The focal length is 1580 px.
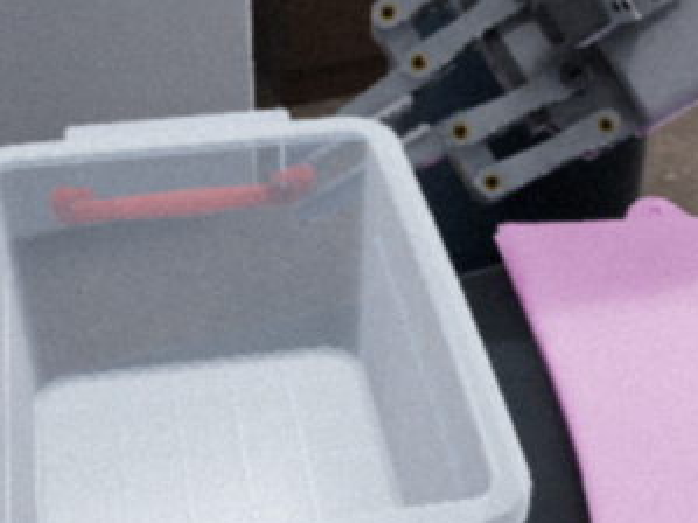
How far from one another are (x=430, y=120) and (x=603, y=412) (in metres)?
0.370

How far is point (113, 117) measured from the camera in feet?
6.459

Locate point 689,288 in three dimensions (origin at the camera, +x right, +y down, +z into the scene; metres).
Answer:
(0.127, 0.010, 0.585)

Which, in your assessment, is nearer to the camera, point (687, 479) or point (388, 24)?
point (687, 479)

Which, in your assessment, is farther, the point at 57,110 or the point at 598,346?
the point at 57,110

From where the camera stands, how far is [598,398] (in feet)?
1.741

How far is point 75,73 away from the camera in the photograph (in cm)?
191.5

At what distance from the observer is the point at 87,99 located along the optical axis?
194.1 cm

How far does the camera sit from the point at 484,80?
835 millimetres

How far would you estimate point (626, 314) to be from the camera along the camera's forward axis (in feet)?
1.877

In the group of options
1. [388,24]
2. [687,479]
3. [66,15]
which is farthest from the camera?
[66,15]

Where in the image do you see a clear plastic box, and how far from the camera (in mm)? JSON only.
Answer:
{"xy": [155, 304], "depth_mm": 542}

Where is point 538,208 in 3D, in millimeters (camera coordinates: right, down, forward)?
(105, -29, 876)

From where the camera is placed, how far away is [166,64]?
6.417ft

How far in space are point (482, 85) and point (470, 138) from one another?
12.13 inches

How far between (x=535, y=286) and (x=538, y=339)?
25 millimetres

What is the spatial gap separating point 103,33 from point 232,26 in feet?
0.531

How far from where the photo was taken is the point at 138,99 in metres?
1.968
